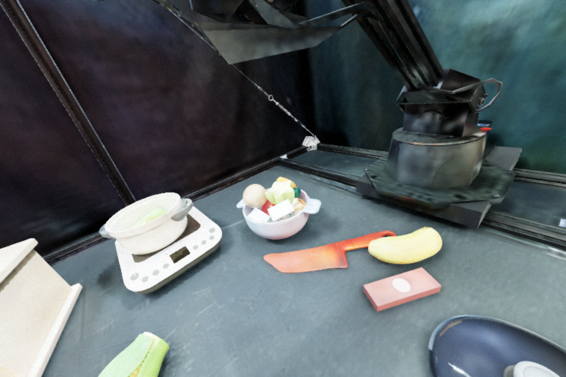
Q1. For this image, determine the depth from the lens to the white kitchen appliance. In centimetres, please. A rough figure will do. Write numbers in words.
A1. Thirty centimetres.

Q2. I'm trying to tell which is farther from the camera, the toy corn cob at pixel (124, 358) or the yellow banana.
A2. The yellow banana.

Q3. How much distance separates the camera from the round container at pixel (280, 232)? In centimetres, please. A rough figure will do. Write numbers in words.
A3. Thirty-one centimetres.

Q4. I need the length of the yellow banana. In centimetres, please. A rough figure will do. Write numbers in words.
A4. Eight centimetres.

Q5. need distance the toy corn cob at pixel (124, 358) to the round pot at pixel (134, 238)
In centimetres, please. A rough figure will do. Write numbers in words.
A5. Sixteen centimetres.

